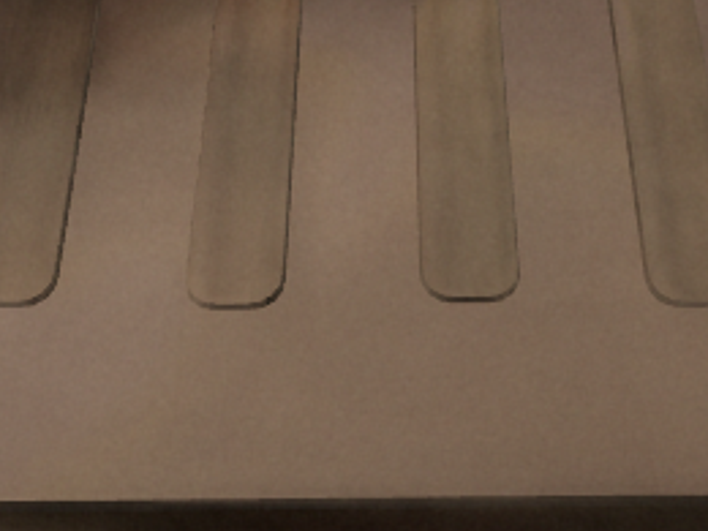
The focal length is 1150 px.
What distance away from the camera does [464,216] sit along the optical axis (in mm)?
93

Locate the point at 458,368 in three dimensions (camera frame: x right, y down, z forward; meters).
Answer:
(0.008, 0.008, 0.087)

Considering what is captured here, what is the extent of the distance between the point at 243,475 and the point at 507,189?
3.1cm

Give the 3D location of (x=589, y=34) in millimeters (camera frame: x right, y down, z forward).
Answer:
(21, -21, 102)

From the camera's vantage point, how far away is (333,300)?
90 millimetres

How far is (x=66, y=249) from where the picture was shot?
0.307 ft

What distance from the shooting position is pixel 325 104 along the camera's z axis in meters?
0.099

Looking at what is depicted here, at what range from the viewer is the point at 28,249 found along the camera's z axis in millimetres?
93

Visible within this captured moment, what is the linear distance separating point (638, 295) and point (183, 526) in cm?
4.1

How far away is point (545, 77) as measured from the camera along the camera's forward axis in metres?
0.100

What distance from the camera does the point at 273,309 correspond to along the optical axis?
90mm

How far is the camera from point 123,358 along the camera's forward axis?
89mm

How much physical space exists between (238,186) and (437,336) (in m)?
0.021

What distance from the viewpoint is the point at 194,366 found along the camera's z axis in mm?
88

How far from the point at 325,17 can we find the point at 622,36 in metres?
0.027

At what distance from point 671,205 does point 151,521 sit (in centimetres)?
4.9

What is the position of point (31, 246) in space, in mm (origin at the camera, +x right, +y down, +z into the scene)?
(-26, -2, 93)
